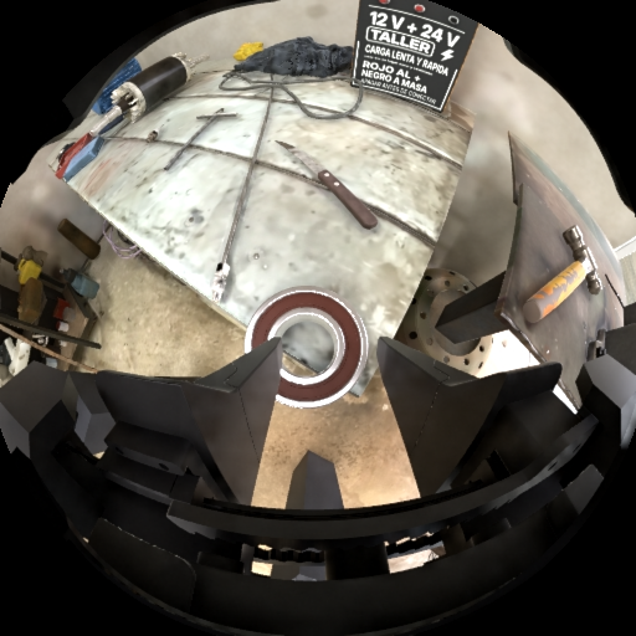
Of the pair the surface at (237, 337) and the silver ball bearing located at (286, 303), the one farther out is the surface at (237, 337).
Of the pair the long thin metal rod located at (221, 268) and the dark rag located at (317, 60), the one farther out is the dark rag.
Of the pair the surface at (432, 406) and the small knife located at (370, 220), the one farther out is the small knife located at (370, 220).
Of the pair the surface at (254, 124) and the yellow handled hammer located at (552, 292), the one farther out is the surface at (254, 124).
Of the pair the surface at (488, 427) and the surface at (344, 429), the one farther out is the surface at (344, 429).
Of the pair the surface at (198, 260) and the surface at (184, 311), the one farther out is the surface at (184, 311).
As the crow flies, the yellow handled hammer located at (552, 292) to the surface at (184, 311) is one hundred thirty-three centimetres.
